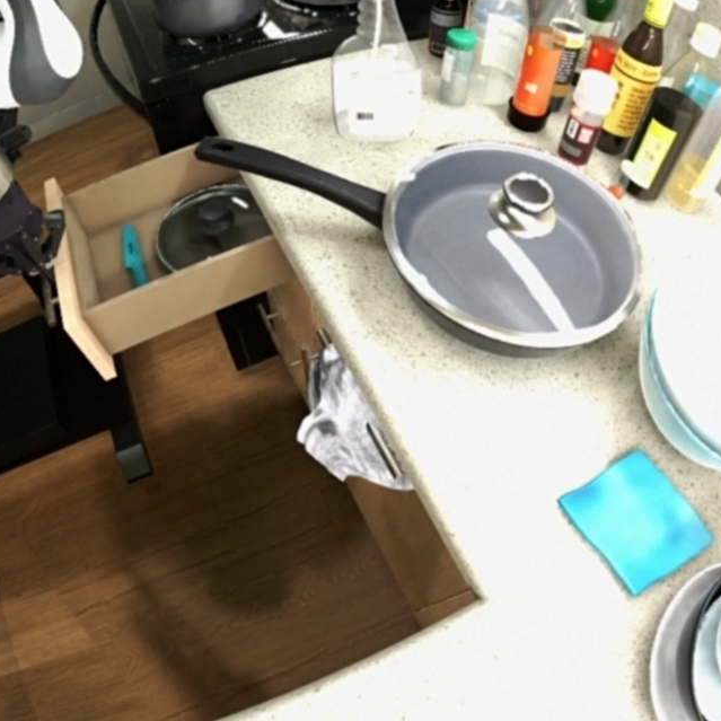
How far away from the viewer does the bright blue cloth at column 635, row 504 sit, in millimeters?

426

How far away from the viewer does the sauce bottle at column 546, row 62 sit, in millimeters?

584

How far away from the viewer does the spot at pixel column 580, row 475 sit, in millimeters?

450

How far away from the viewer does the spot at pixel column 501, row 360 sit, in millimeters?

506

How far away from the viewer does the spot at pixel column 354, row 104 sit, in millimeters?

600

